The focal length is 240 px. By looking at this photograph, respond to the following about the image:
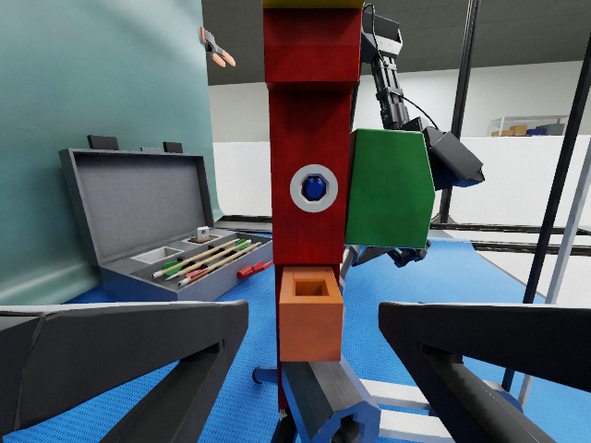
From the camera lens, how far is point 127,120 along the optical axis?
465mm

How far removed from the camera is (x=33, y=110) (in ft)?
1.056

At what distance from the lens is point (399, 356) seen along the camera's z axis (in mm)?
80

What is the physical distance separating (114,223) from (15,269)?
0.122 metres

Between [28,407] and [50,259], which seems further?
[50,259]

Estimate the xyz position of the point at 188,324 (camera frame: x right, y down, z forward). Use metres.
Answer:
(-0.023, 0.022, 0.051)

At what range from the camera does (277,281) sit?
0.110m

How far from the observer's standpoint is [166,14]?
55.5 cm

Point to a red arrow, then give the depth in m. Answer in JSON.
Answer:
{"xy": [188, 278], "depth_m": 0.324}

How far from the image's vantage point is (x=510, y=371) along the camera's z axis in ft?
0.441

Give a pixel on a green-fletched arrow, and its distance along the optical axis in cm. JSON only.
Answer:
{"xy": [241, 244], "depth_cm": 46.2}

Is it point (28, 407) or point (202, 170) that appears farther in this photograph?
point (202, 170)

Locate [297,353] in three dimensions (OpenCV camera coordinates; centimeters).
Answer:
(0.1, 4.7, 8.4)

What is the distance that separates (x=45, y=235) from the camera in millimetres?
339

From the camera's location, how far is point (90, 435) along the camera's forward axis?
0.172 m

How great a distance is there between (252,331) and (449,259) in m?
0.423

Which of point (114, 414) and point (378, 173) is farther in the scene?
point (114, 414)

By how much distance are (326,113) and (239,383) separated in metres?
0.233

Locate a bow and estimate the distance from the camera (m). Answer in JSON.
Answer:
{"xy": [304, 142], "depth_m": 0.089}

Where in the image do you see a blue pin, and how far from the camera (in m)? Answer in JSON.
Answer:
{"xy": [317, 187], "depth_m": 0.093}

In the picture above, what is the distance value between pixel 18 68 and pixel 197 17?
1.748ft
